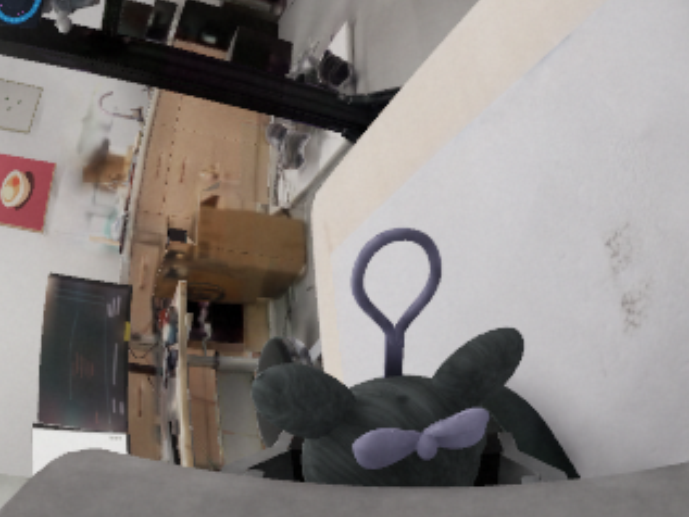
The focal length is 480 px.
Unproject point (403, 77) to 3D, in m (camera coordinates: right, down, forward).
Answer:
(0.204, -0.662, 1.670)

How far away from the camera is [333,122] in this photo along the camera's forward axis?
1.257 m

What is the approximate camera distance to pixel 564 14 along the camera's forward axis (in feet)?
0.853

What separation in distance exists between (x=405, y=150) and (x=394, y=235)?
30.9 centimetres

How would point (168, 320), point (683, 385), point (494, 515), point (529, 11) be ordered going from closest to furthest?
point (494, 515) → point (683, 385) → point (529, 11) → point (168, 320)

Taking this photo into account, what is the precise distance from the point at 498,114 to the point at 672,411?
7.98 inches

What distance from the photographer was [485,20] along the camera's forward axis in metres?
0.333

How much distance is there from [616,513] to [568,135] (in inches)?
7.79

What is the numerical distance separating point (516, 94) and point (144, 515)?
28.0cm

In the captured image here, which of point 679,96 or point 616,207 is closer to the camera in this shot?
point 679,96

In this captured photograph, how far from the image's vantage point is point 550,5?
27.1 cm

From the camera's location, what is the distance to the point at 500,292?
0.268m

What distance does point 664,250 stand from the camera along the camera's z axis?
176 millimetres

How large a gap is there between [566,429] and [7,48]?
50.34 inches

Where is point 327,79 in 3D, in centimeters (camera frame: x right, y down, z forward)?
(-8.6, -73.7, 191.0)

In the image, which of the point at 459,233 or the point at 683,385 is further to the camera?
the point at 459,233

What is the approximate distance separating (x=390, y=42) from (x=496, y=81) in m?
1.658

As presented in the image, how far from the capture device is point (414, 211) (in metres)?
0.358

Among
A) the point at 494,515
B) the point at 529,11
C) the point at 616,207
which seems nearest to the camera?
the point at 494,515

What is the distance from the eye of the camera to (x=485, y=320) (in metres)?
0.277

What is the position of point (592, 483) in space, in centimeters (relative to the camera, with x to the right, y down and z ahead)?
(6.1, 6.0, 10.4)

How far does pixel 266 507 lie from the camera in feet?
0.355

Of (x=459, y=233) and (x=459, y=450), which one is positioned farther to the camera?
(x=459, y=233)
